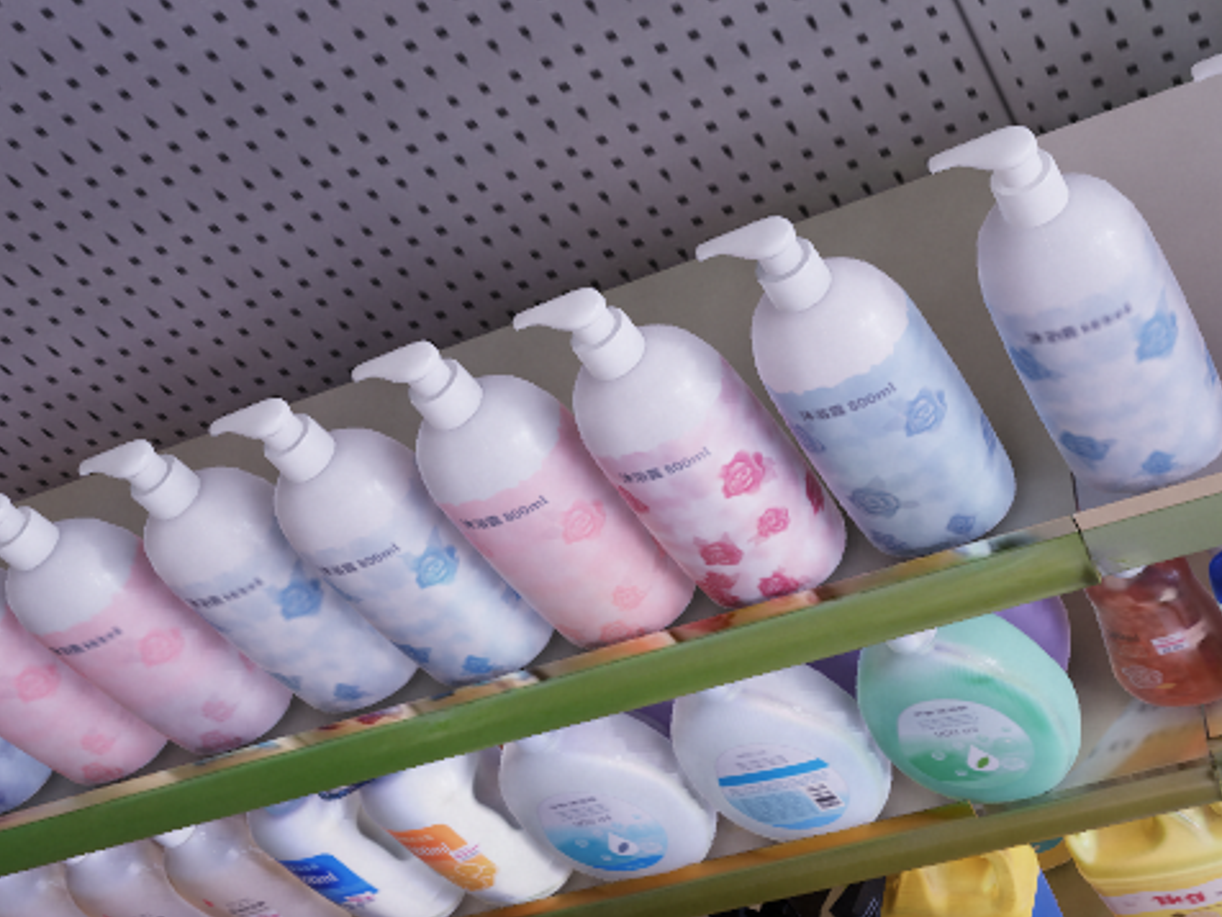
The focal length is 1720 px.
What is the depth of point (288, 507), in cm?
98.5
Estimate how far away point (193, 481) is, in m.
1.021
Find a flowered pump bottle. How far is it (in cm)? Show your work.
Location: (1056, 255)
Edges: (1004, 341), (1167, 267)
Apparent span = √((1167 - 1004)² + (341 - 267)²) = 179 px
Physical span ≈ 9.1 cm
Distance = focal length × physical span / apparent span = 1720 × 9.1 / 179 = 87.4 cm
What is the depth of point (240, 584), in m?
1.032
